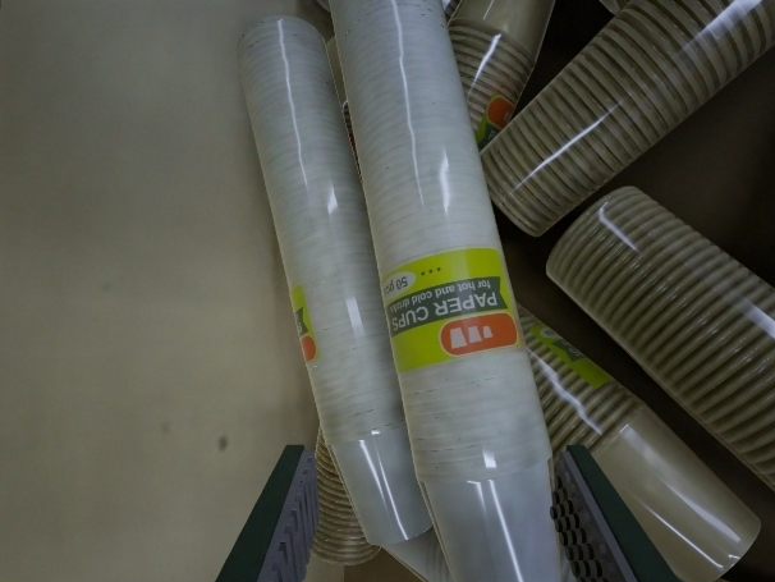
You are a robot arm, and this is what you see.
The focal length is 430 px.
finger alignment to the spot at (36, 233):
Left: 16.9 cm, up: 5.0 cm.
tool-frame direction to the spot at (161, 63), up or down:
Up.
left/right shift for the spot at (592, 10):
Right: 8.8 cm.
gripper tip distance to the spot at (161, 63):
24.7 cm.
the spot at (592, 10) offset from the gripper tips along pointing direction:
16.5 cm.
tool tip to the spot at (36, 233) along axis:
9.0 cm.
